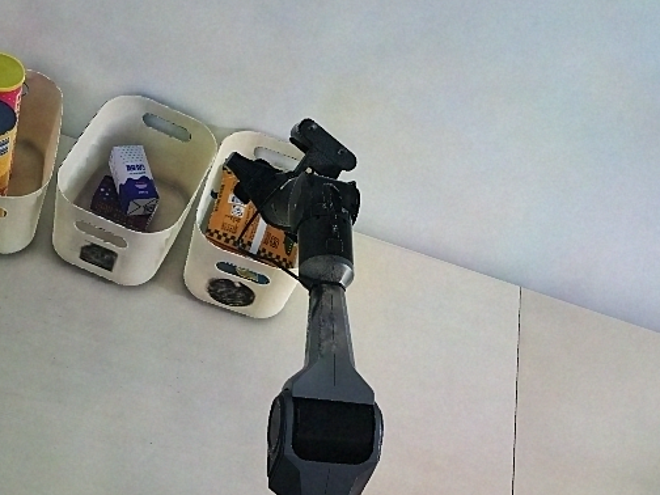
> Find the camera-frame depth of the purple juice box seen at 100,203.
About 5.2 feet from the camera.
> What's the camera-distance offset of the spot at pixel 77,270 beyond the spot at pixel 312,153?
Around 1.1 feet deeper.
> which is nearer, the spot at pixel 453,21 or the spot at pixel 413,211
The spot at pixel 453,21, by the look of it.
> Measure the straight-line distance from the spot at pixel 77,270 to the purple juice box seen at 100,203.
Just about 0.4 feet.
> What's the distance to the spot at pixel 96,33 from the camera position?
Maybe 5.0 feet.
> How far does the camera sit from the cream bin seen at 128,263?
The cream bin seen at 128,263 sits about 4.9 feet away.
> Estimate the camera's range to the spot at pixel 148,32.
Maybe 4.9 feet.
